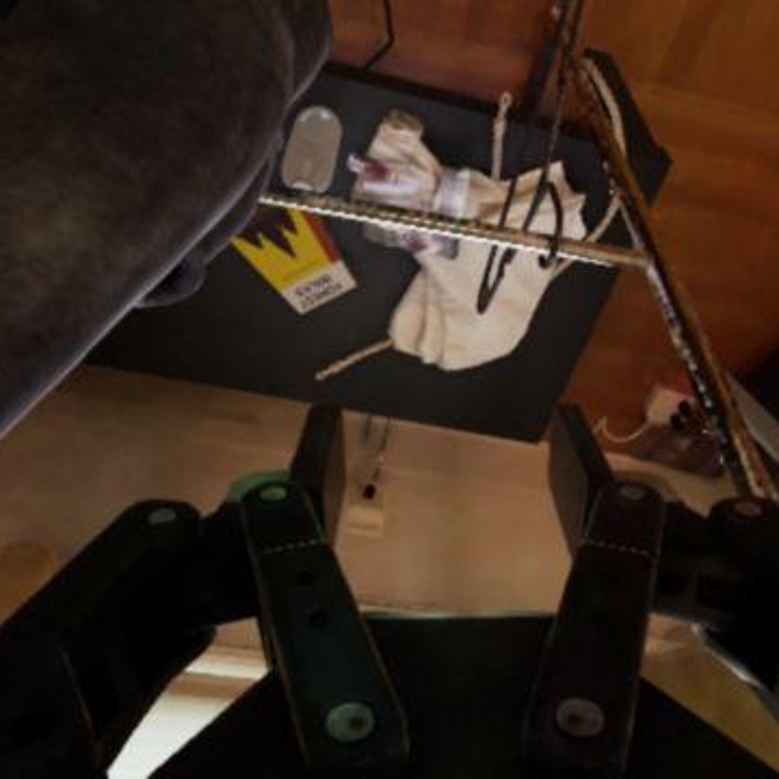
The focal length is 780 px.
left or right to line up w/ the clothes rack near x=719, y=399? right
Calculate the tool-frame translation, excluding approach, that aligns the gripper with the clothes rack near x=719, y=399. 194 mm to the right, then 146 mm down
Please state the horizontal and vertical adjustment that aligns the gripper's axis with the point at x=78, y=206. 128 mm to the left, then 31 mm up
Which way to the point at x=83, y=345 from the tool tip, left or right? left
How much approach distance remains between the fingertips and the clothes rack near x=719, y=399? 320 mm
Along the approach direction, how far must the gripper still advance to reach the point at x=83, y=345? 82 mm
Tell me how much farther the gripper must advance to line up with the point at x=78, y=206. 108 mm
